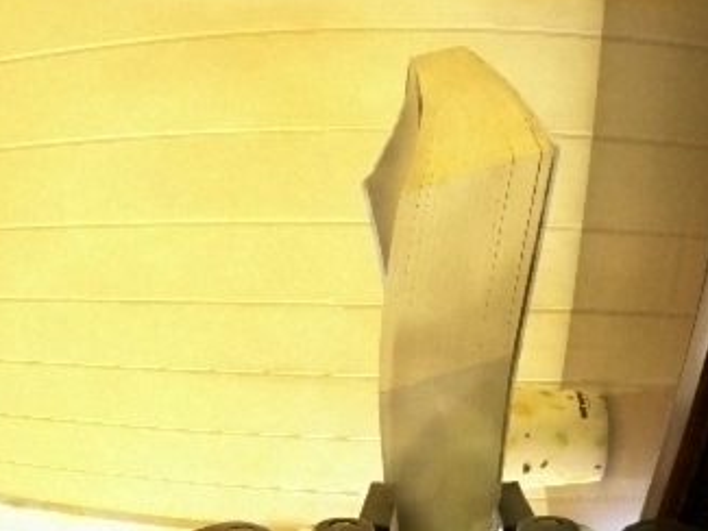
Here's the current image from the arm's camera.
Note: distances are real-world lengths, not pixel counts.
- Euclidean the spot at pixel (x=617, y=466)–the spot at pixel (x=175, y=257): 43.0 cm.
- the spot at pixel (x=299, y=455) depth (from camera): 73.6 cm.
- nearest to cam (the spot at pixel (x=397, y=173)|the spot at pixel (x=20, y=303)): The spot at pixel (x=397, y=173).
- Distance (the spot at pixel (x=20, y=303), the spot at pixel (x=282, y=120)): 36.0 cm.
